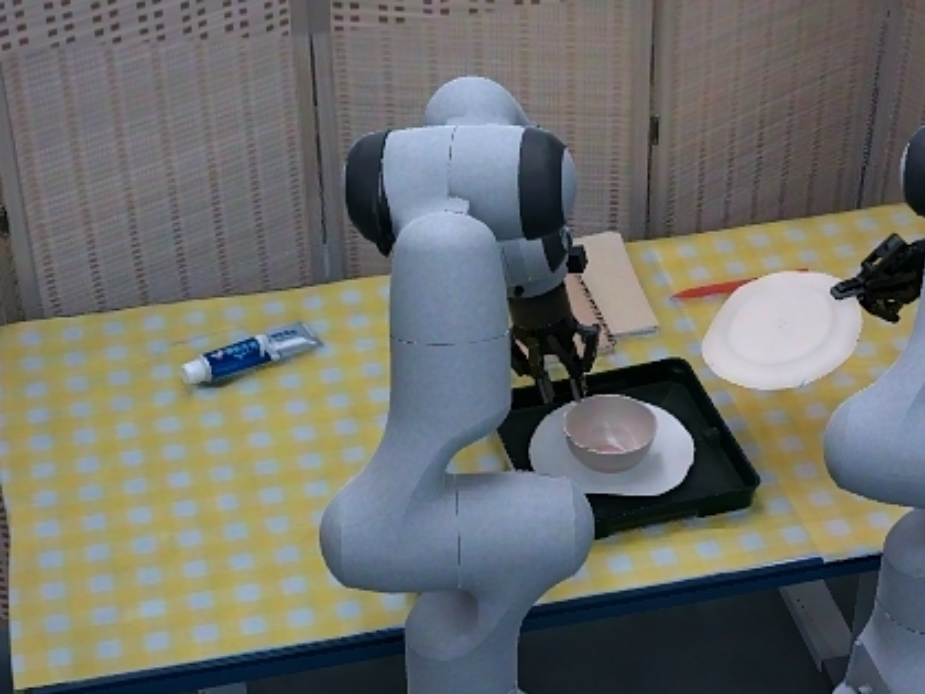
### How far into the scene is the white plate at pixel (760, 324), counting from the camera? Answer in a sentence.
The range from the camera to the white plate at pixel (760, 324) is 2.44 metres.

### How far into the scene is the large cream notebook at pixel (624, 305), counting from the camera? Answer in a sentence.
The range from the camera to the large cream notebook at pixel (624, 305) is 2.73 metres.

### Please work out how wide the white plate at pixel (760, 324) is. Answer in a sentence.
Measured across, the white plate at pixel (760, 324) comes to 0.20 metres.

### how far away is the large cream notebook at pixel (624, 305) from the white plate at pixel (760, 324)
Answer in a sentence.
Going straight from the white plate at pixel (760, 324) to the large cream notebook at pixel (624, 305) covers 0.34 metres.

